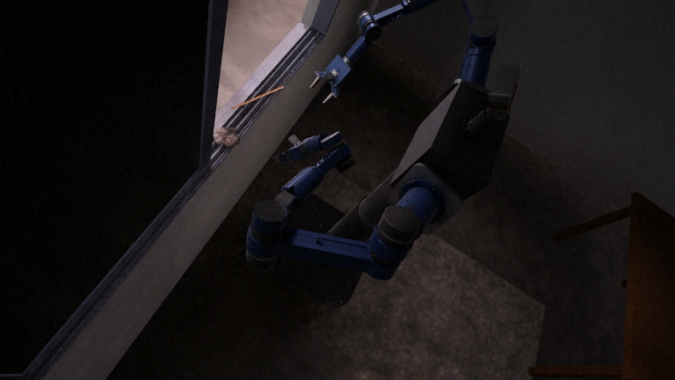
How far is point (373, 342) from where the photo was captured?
240.2 cm

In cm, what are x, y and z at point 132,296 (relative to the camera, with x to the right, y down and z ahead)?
(-74.4, 38.7, 140.2)

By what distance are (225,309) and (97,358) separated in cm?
78.2

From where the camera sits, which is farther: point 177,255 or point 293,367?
point 293,367

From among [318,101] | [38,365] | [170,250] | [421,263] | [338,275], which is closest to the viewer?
[38,365]

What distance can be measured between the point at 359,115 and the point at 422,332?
168.0 cm

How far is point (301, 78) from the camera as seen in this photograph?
1965 millimetres

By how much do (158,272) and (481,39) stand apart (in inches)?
57.95

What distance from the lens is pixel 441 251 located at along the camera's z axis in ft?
9.345

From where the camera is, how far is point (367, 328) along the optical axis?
7.962 ft

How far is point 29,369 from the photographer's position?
964mm

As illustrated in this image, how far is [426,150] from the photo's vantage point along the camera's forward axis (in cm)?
101.2

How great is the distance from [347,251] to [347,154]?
31.7cm

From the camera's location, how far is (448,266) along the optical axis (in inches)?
110.76

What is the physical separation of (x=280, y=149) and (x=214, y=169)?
1354mm

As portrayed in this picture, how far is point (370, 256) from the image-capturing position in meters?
0.901

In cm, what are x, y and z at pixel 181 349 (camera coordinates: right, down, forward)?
(-82.4, 84.2, 204.3)

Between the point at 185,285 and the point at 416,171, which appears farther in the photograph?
the point at 185,285

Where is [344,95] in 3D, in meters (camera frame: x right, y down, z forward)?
(0.054, -0.767, 3.141)

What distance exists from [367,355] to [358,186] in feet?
3.724

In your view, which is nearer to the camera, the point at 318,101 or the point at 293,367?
the point at 293,367

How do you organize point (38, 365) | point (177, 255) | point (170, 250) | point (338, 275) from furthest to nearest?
point (338, 275)
point (177, 255)
point (170, 250)
point (38, 365)

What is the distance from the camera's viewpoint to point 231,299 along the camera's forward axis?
2.226 meters
